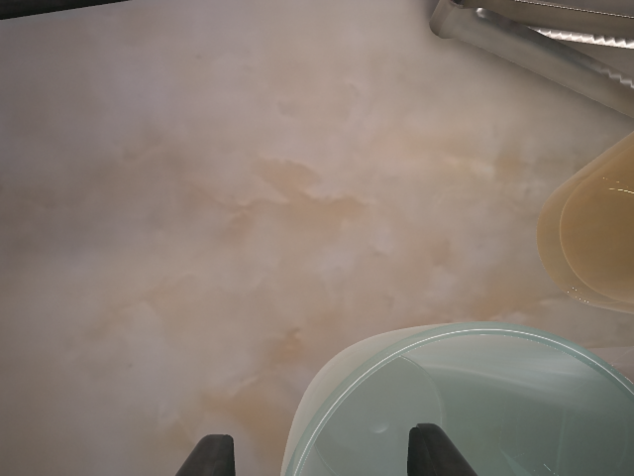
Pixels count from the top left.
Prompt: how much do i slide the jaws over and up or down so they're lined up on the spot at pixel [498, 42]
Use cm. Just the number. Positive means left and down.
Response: (-8.0, -5.5)

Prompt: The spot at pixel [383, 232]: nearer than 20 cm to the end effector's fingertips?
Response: yes

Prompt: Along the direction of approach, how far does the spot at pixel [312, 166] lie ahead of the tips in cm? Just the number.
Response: 13.9

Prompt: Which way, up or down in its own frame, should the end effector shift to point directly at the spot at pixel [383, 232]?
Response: down

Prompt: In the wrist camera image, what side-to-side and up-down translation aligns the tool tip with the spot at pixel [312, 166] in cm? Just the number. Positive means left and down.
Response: (+0.0, -0.8)

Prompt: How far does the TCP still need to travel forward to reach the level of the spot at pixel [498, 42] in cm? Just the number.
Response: 16.2

